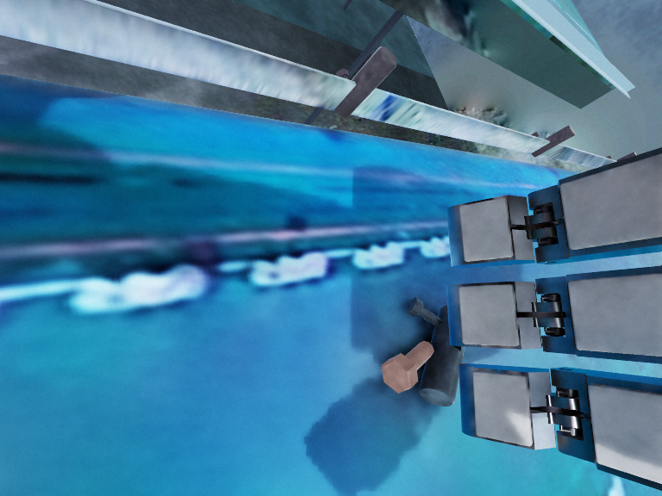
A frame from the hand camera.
Would you say the grey rail at (246,69) is behind the pinkish-brown bolt at (396,373), depth-wise, from the camera's view?
yes
Tell me which of the point at (271,66) and the point at (142,225) is more distant from the lens.
point at (271,66)
Range to the point at (361,294), in mm?
230
The point at (97,191) — depth, in mm?
160
How much larger is the depth of the point at (260,236) than that of the point at (556,375), in mm?
59
Checking: how far is the point at (523,376) from my camera right now, in mm?
141
